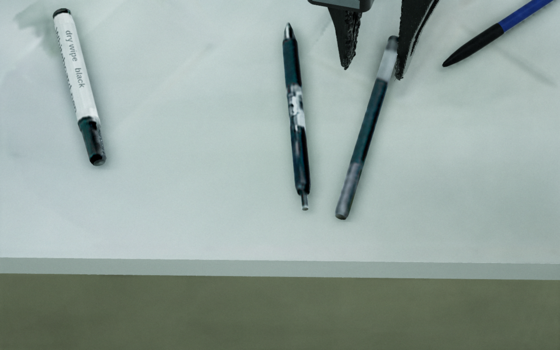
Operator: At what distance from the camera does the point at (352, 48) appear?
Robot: 1.38 m
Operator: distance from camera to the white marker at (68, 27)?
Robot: 1.43 m
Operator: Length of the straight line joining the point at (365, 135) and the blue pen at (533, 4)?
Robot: 0.15 m
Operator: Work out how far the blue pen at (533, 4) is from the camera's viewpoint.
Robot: 1.41 m
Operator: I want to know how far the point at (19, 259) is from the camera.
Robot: 1.37 m
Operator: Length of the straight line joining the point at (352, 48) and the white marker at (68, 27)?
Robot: 0.20 m
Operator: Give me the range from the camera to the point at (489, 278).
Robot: 1.36 m
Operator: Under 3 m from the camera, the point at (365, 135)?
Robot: yep
